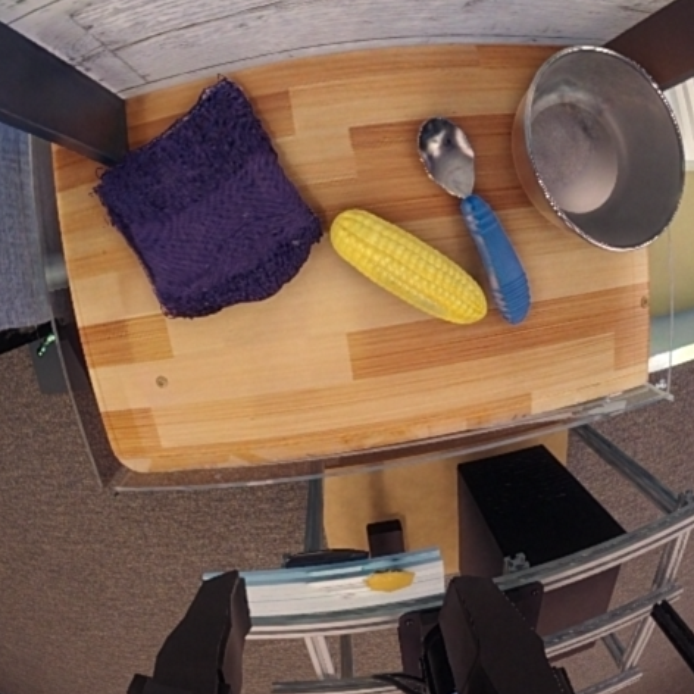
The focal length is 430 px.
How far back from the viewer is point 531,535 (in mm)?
470

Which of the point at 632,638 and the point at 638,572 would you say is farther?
the point at 638,572

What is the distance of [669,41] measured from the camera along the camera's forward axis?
0.496 ft

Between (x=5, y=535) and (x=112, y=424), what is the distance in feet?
3.816

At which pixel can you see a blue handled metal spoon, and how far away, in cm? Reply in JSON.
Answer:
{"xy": [441, 147], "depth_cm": 22.6}

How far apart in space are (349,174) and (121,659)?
1572 millimetres

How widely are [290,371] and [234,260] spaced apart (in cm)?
7.4

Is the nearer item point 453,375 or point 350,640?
point 453,375

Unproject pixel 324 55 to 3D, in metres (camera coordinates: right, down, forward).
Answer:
(-0.012, -0.168, 0.211)

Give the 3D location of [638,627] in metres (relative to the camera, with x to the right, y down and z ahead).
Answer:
(0.399, 0.393, 0.417)

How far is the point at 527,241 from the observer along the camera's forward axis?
0.243m

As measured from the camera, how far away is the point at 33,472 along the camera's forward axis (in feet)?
2.783

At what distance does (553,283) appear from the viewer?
0.250 meters

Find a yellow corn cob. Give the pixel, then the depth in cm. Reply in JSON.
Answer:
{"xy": [416, 268], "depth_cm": 21.3}

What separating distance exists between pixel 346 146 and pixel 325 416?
16.1cm

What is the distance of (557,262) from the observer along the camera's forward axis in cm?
24.7

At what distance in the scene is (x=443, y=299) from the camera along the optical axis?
0.217 meters

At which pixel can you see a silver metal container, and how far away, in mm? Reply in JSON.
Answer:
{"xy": [597, 153], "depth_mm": 229}

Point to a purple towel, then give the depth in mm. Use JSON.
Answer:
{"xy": [178, 185], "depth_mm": 211}

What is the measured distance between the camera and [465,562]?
66.8cm

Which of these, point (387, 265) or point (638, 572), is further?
point (638, 572)
